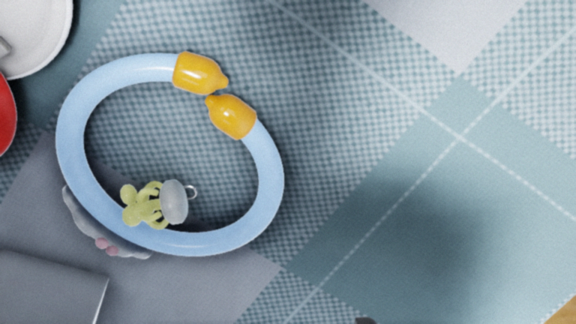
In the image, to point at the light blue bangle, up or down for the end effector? up
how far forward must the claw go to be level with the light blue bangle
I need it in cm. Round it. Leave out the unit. 5
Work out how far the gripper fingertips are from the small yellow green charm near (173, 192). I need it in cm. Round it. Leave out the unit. 6
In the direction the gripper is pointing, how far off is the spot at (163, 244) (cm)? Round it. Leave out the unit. 5
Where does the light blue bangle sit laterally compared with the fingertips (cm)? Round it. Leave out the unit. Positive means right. -4
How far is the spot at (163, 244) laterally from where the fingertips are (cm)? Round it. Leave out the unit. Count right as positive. -3
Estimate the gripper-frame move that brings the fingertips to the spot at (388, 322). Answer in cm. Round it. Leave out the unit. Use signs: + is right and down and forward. +3, +5, +6
